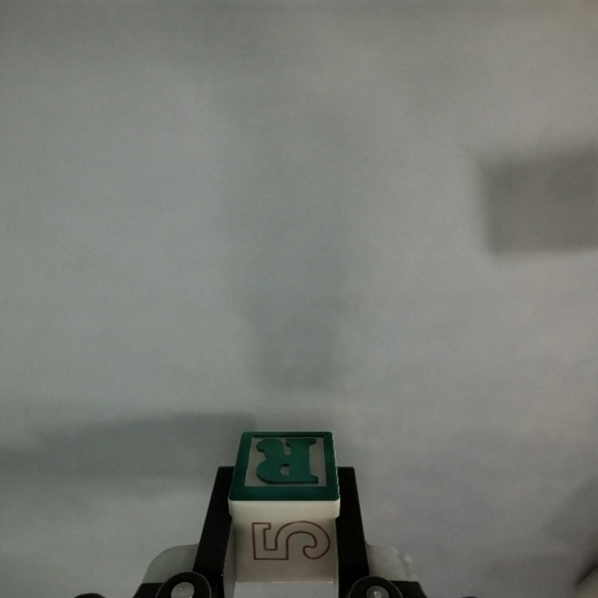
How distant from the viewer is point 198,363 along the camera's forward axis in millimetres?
154

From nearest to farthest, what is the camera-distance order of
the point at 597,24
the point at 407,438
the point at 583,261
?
the point at 597,24, the point at 583,261, the point at 407,438

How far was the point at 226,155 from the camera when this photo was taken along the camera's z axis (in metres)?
0.131

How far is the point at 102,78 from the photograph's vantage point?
0.124m

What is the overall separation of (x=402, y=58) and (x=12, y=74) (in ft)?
0.358

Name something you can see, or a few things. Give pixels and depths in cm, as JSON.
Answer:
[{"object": "wooden block", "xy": [292, 535], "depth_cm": 12.0}]

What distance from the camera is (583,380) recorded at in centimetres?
15.6

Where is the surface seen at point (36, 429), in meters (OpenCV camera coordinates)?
(-0.097, 0.048, 0.163)

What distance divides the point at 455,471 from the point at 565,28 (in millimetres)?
148

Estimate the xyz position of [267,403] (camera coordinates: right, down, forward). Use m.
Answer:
(-0.011, 0.037, 0.159)

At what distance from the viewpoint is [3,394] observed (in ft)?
0.520

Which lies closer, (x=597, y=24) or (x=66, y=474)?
(x=597, y=24)

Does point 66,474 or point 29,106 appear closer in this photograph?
point 29,106

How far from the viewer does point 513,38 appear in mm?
121

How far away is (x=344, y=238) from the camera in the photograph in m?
0.139

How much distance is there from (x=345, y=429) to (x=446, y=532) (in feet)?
0.212

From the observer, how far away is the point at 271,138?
130mm

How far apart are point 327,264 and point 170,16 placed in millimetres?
82
